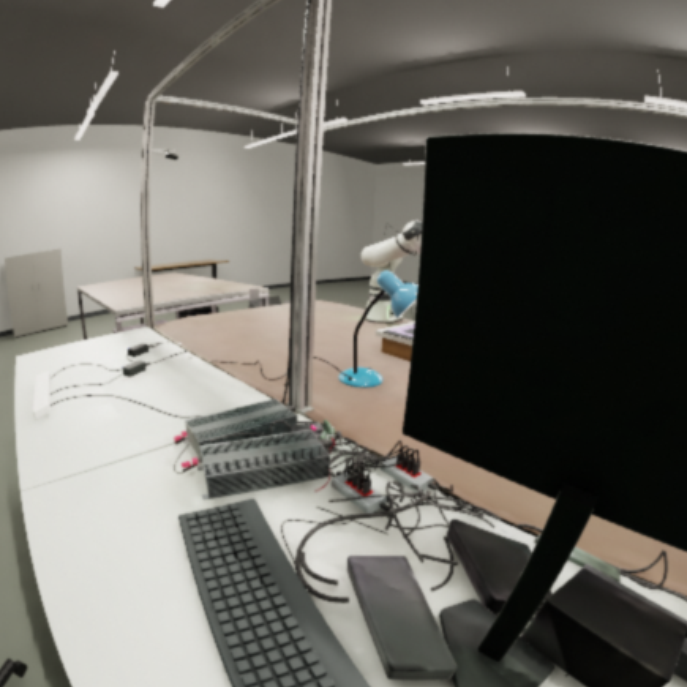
Quick check: how far is the screen at (683, 332) from the black power brick at (401, 659)? [m] Roughly is fine. -> 0.42 metres.
I'm wondering how far the point at (248, 16) is from the black box at (629, 638). [m] Roughly is fine. -> 1.61 metres.
Could you estimate how far the black box at (629, 638) is from the camera? [m] Roughly is fine. -> 0.24 metres.
I want to know how far the keyboard at (274, 668) is from the camera. [m] Roughly is fine. -> 0.30 metres.
Give me the difference in range between the black power brick at (401, 659) and the screen at (683, 332), the first being farther. [m] Roughly is fine. -> 0.11 metres.
Is the camera more than 1.2 metres away from the point at (307, 272)? -> No.
Let me know the depth of the point at (63, 457). [m] Roughly is fine. -> 0.66 metres.
If I'm looking through this camera, how far away is the point at (299, 403)? [m] Roughly is fine. -> 0.95 metres.
